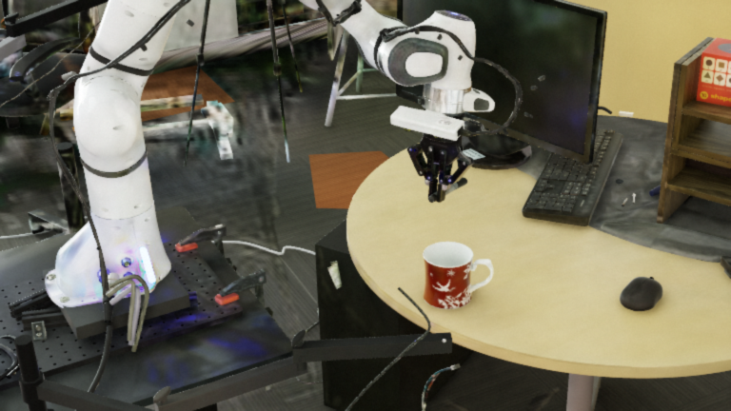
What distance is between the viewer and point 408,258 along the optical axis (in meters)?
2.294

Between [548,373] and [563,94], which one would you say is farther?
[548,373]

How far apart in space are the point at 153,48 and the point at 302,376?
145.9 cm

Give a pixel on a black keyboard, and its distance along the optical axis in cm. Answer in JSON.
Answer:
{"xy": [551, 199], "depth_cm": 244.5}

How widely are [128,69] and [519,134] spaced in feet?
3.214

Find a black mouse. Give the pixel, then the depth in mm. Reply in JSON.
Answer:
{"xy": [645, 297], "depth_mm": 2111}

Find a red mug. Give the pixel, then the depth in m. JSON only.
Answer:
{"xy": [455, 283], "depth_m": 2.107}

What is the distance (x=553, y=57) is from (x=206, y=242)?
826 millimetres

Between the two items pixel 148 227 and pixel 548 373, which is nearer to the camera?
pixel 148 227

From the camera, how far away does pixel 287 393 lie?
3.094m

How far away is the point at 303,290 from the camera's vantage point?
3.538 metres

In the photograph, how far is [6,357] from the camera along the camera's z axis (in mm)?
1990

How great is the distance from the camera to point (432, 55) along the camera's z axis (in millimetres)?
2034

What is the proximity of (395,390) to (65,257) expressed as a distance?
1083mm

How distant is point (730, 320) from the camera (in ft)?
6.822

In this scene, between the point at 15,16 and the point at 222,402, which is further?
the point at 222,402

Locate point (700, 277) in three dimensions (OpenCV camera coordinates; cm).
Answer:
(63.7, 13.7, 220.8)

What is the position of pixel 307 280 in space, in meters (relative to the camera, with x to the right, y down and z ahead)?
(-0.178, 0.231, 3.590)

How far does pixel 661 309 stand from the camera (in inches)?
83.22

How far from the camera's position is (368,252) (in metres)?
2.317
